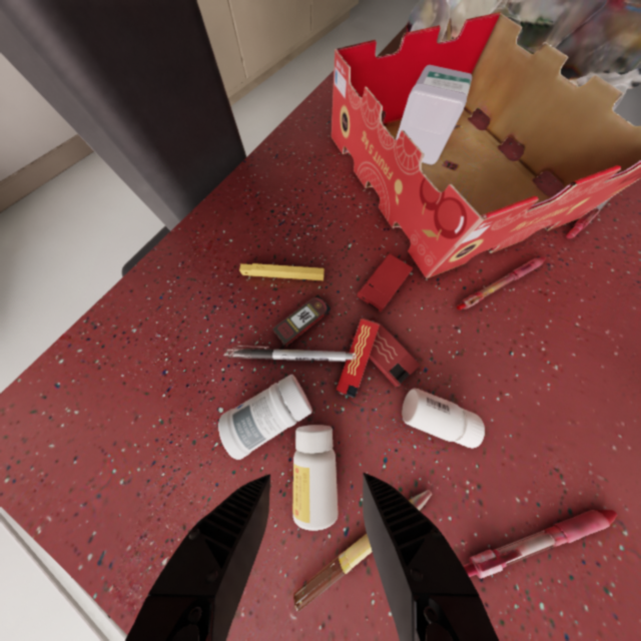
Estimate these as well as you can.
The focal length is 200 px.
Input: How far away from the viewer does the small white pill bottle at (440, 412) sit?
Output: 172 millimetres
Input: I'd like to know which is nearer the camera: the yellow label pill bottle at (314, 470) or pixel (595, 428).
Output: The yellow label pill bottle at (314, 470)
Input: From the viewpoint of this shot, is pixel (64, 559) under 70 millimetres away?
Output: No
Input: Measure the straight-line distance from the red cardboard tray at (597, 157) to the red pen at (561, 530).
Output: 409 millimetres
